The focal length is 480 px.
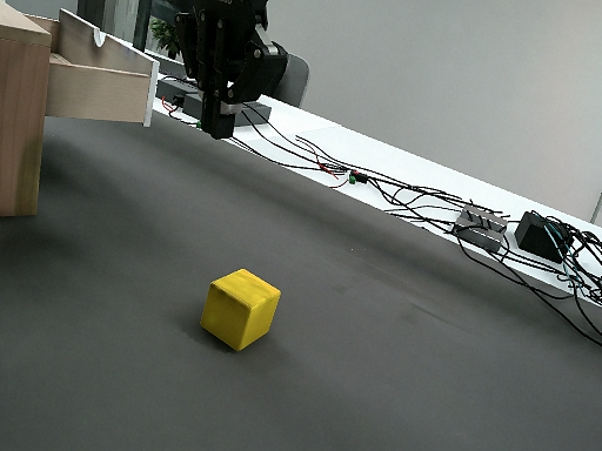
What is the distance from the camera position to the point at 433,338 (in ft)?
1.86

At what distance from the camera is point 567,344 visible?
0.66 m

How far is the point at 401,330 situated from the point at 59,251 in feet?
1.27

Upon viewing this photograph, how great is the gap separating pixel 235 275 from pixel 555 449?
1.121 ft

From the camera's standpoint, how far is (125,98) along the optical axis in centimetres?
57.5

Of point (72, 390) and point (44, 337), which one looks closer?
point (72, 390)

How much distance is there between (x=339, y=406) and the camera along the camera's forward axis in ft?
1.38

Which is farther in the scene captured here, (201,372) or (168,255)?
(168,255)

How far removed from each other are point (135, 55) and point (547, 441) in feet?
2.04

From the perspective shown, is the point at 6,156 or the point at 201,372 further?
the point at 6,156

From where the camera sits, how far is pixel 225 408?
0.38 meters

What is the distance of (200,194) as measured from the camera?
0.76 metres

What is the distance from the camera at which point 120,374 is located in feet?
1.25

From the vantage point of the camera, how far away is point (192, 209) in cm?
69.8

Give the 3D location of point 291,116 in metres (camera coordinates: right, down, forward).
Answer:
(-0.033, -0.354, 1.578)

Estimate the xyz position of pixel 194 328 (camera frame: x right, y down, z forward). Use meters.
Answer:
(-0.101, 0.097, 0.459)

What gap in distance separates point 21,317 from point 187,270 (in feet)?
0.58
